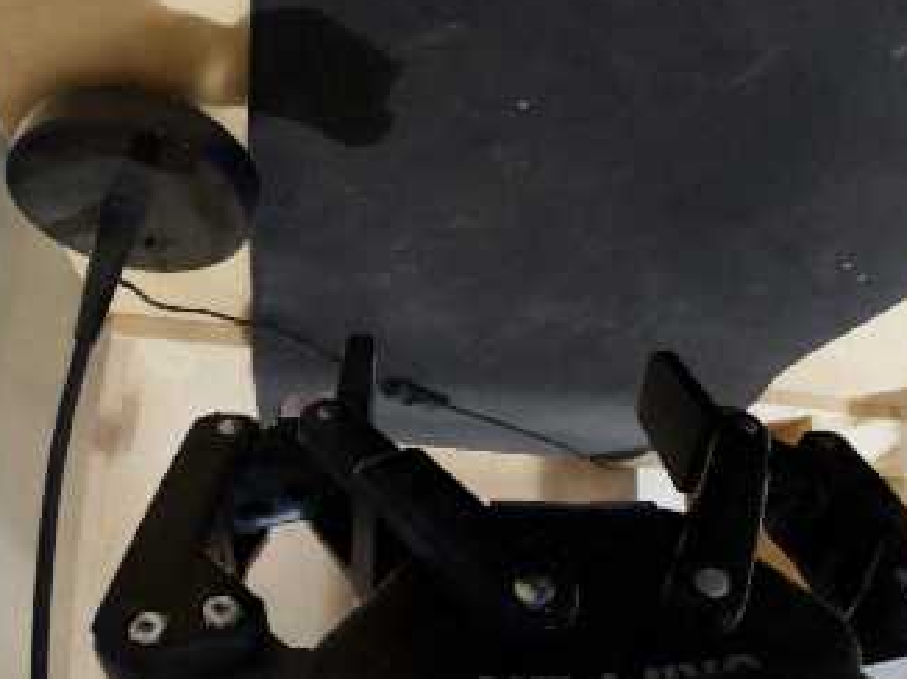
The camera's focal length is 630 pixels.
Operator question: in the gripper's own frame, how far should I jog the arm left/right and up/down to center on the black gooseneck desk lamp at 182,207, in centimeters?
12.5 centimeters to the left / 2.2 centimeters up.
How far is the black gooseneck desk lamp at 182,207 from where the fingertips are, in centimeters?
16.4 centimeters.
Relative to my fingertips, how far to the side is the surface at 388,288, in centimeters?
3.9 centimeters to the left.
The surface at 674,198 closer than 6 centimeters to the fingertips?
Nope.
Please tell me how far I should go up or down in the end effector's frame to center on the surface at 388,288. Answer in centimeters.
4.8 centimeters down.
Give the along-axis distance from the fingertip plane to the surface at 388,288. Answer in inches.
7.3 inches.
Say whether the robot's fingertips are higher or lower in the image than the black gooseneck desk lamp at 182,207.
Lower.
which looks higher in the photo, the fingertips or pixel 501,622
The fingertips.
